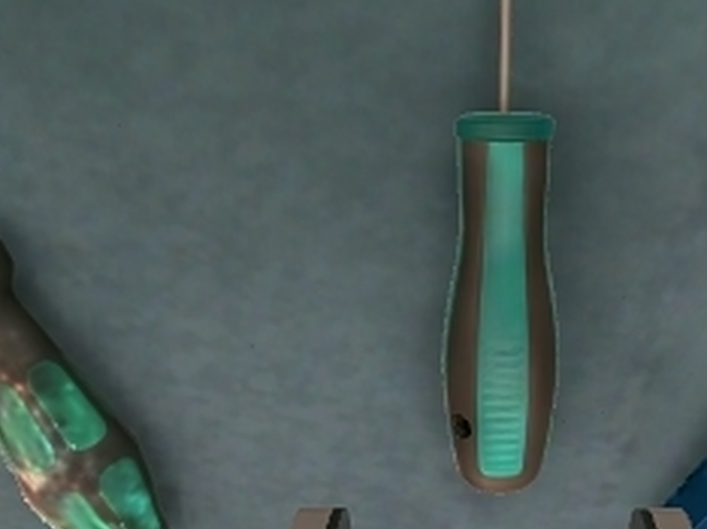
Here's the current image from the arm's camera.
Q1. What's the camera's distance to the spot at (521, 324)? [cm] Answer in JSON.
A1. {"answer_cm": 12.8}

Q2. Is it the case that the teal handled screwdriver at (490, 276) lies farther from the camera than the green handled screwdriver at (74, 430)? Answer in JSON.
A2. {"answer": false}

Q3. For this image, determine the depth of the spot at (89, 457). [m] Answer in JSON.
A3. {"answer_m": 0.161}

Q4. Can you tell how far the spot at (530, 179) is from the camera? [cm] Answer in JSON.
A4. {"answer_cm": 12.4}

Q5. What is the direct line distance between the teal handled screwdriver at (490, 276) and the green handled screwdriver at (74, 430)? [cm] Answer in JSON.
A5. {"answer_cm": 10.1}

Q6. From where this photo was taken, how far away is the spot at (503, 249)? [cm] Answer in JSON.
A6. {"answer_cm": 12.7}

